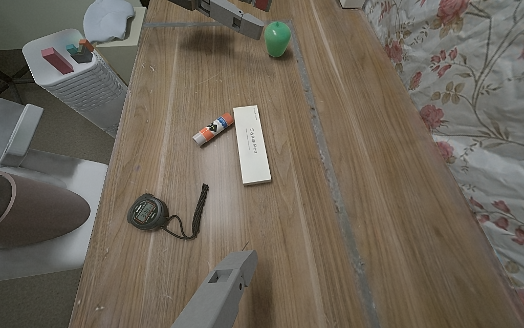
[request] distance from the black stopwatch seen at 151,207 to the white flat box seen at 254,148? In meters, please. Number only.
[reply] 0.226
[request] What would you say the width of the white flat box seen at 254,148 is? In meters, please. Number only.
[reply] 0.058
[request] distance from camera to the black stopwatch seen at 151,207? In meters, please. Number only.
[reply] 0.329
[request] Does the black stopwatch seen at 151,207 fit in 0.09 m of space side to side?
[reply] Yes
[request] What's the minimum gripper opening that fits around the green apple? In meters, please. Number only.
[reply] 0.067
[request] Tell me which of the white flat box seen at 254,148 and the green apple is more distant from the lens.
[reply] green apple
